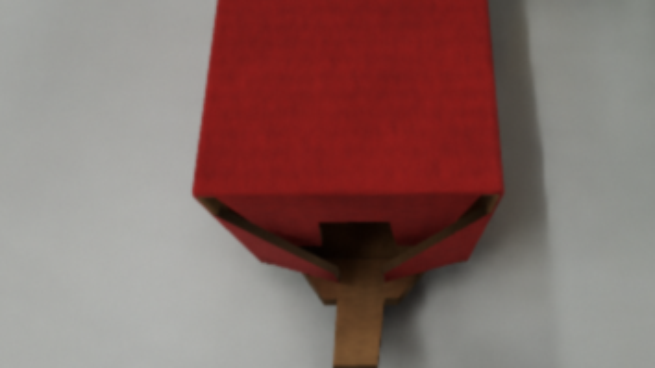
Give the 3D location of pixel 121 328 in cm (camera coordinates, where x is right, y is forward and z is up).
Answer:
(-6.7, 17.6, -4.9)

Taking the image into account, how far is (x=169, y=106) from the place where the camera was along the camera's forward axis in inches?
8.21

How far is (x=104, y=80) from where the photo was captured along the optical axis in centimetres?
21.7

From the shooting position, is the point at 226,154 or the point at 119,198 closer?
the point at 226,154

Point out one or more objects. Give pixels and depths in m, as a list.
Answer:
- carton [382, 37]: 0.128 m

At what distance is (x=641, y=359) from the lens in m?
0.150

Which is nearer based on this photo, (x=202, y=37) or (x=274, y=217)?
(x=274, y=217)

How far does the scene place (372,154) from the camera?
0.116 m

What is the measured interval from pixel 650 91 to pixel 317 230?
145 mm

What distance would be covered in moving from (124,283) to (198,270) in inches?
0.99

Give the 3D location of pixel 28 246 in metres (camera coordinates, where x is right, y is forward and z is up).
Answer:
(-0.103, 0.192, -0.023)

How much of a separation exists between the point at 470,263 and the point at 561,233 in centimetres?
3.4

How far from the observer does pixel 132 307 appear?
17.9 cm

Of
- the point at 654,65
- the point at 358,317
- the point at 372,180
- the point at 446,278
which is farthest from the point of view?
the point at 654,65

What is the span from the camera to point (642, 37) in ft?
0.641

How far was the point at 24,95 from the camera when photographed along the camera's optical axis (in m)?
0.218

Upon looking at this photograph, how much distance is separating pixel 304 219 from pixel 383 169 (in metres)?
0.027

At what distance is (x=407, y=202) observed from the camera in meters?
0.117
